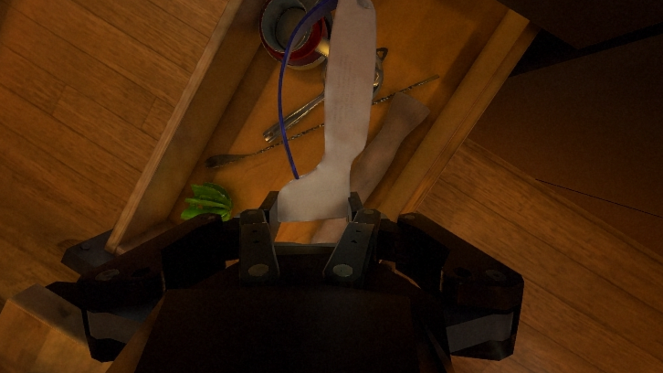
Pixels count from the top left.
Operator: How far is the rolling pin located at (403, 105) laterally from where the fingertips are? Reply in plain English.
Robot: To be in line with the rolling pin located at (403, 105), the fingertips should slide 0.094 m to the right.
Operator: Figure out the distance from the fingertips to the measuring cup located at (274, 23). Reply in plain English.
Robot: The separation between the fingertips and the measuring cup located at (274, 23) measures 0.247 m.
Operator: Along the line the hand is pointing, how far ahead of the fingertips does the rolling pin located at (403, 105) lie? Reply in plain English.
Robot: The fingertips would come level with the rolling pin located at (403, 105) after a forward move of 0.147 m.
